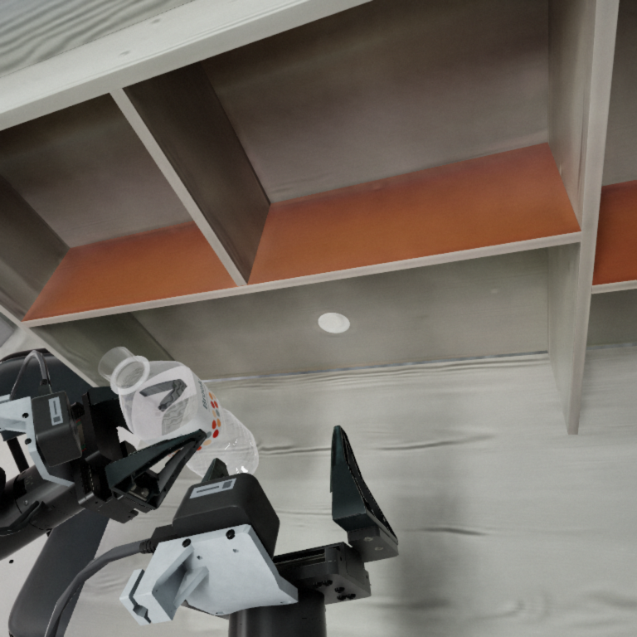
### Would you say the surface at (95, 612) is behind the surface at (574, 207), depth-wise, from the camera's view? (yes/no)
Yes

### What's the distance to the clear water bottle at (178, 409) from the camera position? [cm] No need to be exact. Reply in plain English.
The clear water bottle at (178, 409) sits about 39 centimetres away.

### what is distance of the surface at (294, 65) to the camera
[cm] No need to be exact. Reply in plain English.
Looks like 44 centimetres.

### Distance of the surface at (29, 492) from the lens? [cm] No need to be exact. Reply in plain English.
Roughly 40 centimetres.

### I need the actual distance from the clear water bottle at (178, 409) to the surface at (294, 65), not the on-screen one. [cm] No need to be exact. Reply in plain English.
Close to 32 centimetres.

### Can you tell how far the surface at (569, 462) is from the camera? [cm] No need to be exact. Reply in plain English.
I'd say 59 centimetres.

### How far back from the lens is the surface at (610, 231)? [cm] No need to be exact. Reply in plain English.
I'd estimate 45 centimetres.

